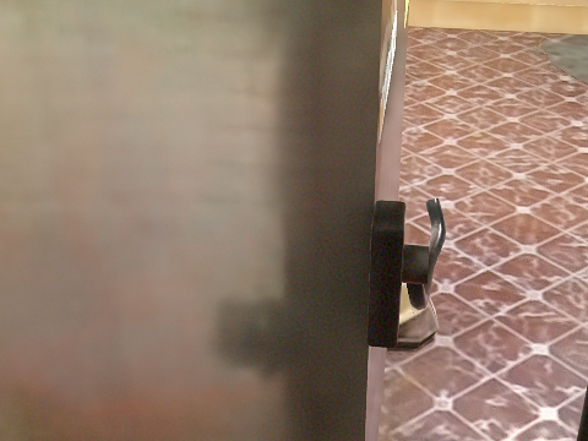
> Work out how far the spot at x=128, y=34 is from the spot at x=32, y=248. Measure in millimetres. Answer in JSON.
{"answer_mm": 194}
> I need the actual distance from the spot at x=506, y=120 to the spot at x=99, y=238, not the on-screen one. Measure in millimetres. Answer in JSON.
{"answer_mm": 1684}
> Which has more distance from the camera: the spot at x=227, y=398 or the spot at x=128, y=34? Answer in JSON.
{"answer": "spot at x=227, y=398"}
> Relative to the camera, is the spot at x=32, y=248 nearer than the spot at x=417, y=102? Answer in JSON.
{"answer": true}
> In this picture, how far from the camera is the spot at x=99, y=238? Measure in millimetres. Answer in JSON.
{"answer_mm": 685}
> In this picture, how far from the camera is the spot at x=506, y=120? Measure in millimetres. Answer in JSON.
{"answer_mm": 2214}
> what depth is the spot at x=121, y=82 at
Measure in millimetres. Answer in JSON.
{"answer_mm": 619}
